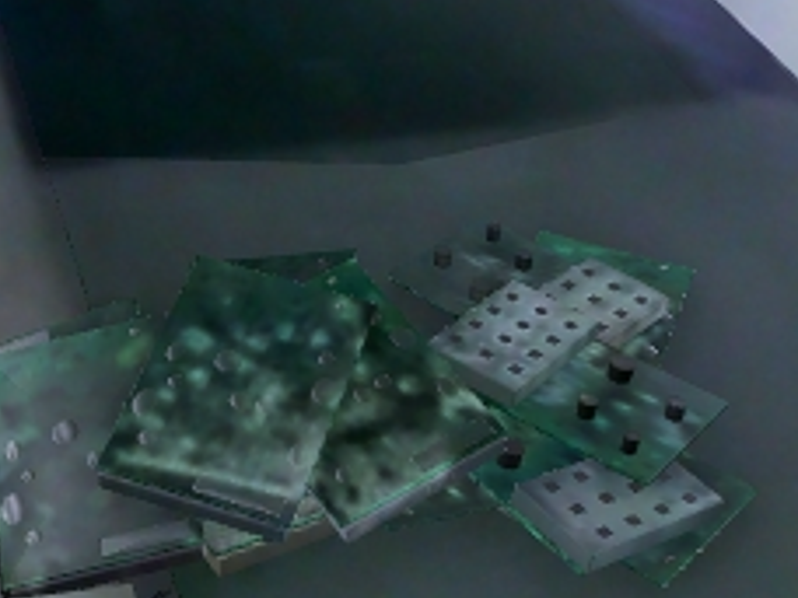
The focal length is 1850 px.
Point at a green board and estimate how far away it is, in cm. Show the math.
Pixel: (190, 428)
Edge pixels: (147, 359), (328, 432)
Apparent size = sqrt((328 - 147)^2 + (432 - 359)^2) = 195 px
Actual size ≈ 5.7 cm
Depth = focal length * actual size / apparent size = 1850 * 5.7 / 195 = 54.1 cm
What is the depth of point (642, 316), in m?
0.610
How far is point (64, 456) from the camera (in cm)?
52.4
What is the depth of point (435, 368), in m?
0.537
